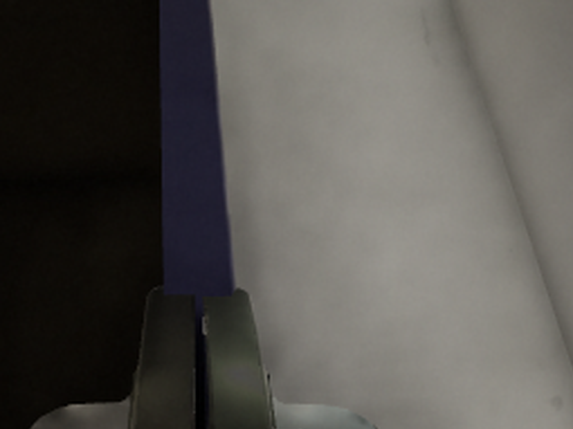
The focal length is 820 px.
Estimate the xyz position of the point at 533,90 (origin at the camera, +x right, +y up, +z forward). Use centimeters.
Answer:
(7.5, 3.8, 26.0)

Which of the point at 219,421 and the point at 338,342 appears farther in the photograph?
the point at 338,342

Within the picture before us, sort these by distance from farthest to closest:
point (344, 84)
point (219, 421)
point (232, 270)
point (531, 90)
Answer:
point (344, 84) → point (531, 90) → point (232, 270) → point (219, 421)

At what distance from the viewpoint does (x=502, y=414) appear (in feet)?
0.743

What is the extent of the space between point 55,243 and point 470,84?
0.538 feet

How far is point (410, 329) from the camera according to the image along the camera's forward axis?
0.240 meters

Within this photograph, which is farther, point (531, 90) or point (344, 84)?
point (344, 84)

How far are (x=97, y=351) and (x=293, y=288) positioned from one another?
0.061 meters

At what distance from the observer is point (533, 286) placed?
0.253 meters

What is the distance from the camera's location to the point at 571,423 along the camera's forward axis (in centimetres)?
22.7

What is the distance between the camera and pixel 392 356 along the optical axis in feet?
0.767

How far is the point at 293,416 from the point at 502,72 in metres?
0.215

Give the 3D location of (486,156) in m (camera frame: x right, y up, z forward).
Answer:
(0.067, 0.020, 0.286)

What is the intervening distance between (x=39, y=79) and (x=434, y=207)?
0.429ft

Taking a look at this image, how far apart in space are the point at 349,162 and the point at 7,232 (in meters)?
0.114

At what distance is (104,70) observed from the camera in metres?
0.218

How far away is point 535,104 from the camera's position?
0.847ft

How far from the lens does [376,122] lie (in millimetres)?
292

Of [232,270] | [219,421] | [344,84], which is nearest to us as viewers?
[219,421]

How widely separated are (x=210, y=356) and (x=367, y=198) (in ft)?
0.568

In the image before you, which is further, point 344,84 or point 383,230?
point 344,84

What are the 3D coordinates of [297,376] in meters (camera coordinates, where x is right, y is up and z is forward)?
(0.003, -0.044, 0.227)

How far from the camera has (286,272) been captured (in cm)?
24.8
